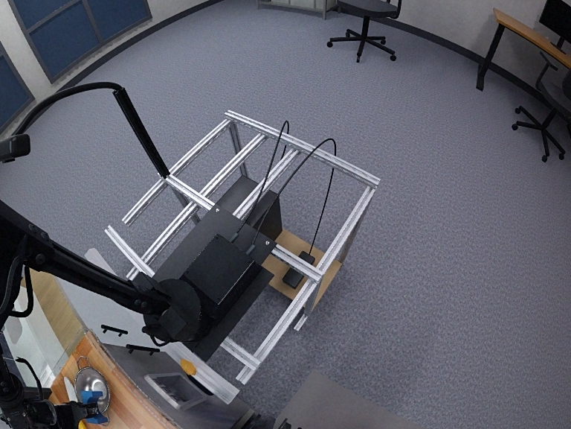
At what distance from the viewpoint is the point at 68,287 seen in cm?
61.3

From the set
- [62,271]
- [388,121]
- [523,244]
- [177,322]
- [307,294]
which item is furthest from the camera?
[388,121]

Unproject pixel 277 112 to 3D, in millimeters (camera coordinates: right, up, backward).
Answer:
(-49, 641, -1601)

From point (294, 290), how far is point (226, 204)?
40.2 cm

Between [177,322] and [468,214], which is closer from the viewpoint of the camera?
[177,322]

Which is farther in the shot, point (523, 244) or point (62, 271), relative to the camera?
point (523, 244)

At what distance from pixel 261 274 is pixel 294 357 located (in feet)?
2.075

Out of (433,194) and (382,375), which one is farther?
(433,194)

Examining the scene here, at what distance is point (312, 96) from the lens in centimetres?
168.3

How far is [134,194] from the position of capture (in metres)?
1.329

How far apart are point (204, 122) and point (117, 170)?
2.105 feet

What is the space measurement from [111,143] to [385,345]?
2032mm

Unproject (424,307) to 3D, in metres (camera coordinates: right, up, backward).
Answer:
(0.592, -0.396, -0.978)

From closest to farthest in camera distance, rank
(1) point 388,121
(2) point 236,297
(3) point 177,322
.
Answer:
(3) point 177,322 → (2) point 236,297 → (1) point 388,121

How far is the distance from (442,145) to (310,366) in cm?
145.1

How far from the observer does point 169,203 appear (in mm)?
1287

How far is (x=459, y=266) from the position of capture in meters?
1.057

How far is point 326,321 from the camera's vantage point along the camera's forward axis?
983 mm

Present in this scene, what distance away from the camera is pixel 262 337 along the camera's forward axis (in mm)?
959

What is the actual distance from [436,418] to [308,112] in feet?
5.769

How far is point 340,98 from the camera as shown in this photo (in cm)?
166.6

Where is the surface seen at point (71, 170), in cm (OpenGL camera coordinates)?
(-154.4, 31.4, -147.4)

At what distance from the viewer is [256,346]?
94.1 cm
